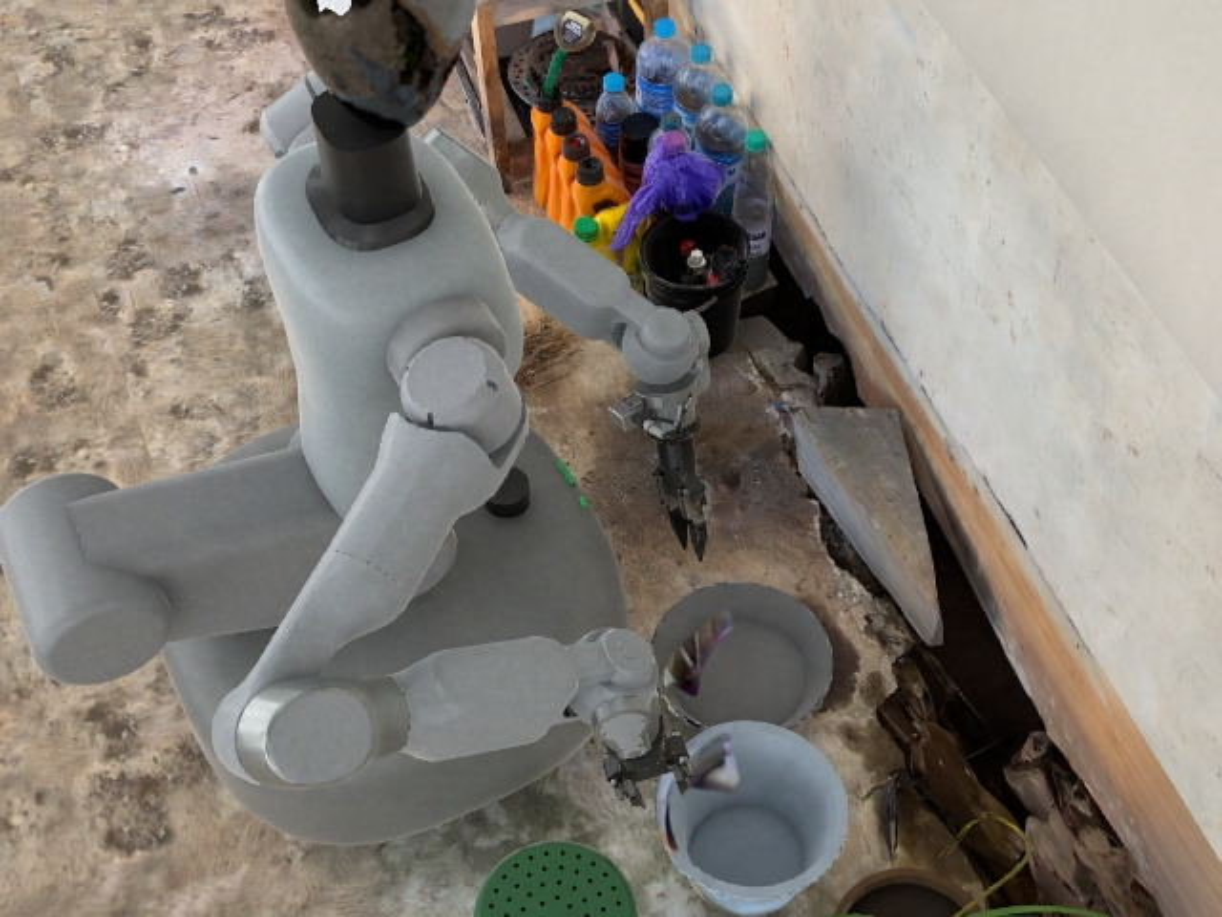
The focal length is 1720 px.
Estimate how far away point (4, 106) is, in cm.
300.1
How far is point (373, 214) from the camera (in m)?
1.617
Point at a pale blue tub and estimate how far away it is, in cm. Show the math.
Position in the image: (762, 814)
Edge pixels: (691, 737), (809, 884)
Apparent size = √((809 − 691)² + (884 − 737)²) = 189 px
Real size ≈ 22.7 cm
Distance = focal length × real size / apparent size = 1720 × 22.7 / 189 = 206.6 cm
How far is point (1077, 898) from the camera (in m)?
2.071
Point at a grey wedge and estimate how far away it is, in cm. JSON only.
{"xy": [848, 447], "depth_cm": 232.5}
